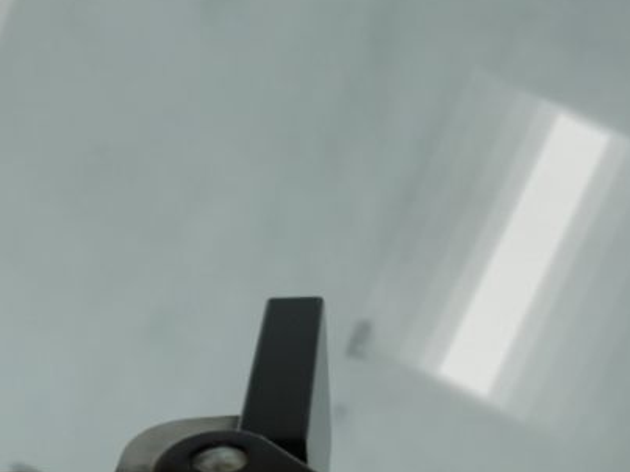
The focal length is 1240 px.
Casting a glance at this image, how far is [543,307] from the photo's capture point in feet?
0.823

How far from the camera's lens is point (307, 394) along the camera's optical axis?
0.130m

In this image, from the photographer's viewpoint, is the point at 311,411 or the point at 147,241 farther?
the point at 147,241

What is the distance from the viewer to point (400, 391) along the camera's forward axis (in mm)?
261

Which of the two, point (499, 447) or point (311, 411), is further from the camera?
point (499, 447)

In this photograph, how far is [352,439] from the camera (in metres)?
0.265

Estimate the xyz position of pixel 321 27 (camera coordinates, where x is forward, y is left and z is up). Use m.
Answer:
(0.256, -0.001, 0.043)

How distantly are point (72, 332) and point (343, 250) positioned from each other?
0.064 metres

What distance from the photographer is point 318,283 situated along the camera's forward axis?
0.263 metres

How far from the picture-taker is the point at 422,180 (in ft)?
0.835

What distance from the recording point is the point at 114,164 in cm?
27.2

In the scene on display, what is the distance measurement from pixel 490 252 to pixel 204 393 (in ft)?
0.229

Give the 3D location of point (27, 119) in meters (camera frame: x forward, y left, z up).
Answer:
(0.276, 0.062, 0.025)

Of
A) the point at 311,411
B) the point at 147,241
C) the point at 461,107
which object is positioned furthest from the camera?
the point at 147,241

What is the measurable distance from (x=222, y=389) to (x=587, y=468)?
7.9 cm

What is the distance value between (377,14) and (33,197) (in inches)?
3.39

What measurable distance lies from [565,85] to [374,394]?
0.076 meters

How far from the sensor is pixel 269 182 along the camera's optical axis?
26.3 centimetres

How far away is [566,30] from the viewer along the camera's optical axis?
0.798 ft

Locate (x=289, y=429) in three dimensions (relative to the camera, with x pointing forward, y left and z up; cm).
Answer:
(12.3, 0.2, -1.9)

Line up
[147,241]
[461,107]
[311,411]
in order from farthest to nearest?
[147,241], [461,107], [311,411]

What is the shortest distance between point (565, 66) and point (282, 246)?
7.0 centimetres
